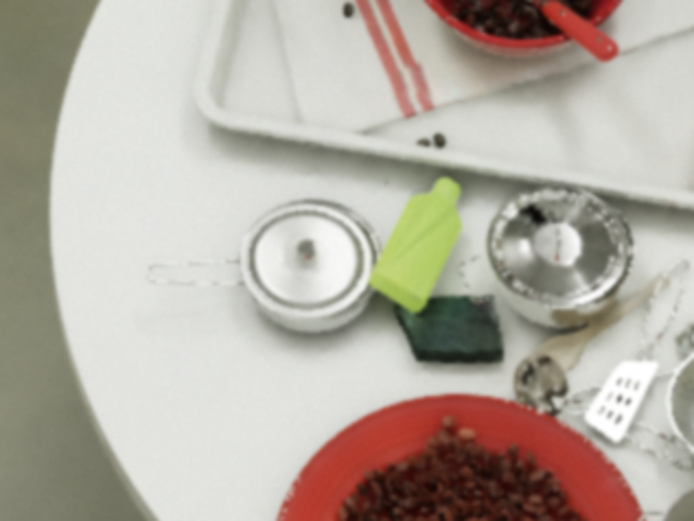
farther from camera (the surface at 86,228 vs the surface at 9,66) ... the surface at 9,66
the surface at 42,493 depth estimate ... 3.38 m
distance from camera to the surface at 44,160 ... 3.56 m
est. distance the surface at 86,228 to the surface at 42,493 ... 0.74 m
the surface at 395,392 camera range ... 2.62 m
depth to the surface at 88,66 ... 2.75 m
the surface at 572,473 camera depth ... 2.57 m
